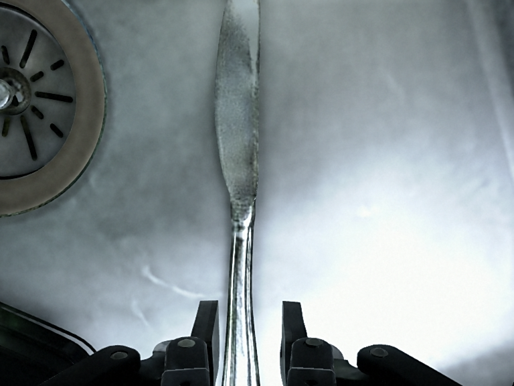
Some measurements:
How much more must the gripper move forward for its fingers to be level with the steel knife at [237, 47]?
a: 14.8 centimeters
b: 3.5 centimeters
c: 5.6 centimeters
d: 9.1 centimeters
c

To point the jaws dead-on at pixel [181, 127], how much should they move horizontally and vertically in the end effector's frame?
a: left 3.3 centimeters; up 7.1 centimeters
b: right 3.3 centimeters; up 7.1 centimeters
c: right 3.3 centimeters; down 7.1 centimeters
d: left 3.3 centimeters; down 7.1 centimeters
a

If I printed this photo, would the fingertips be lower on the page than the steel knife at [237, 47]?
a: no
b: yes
b

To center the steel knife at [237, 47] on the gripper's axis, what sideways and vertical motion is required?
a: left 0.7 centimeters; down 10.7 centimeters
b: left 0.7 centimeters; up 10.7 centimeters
b

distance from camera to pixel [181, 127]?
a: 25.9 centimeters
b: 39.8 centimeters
a

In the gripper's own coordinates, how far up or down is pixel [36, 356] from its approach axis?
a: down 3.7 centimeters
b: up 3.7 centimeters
a

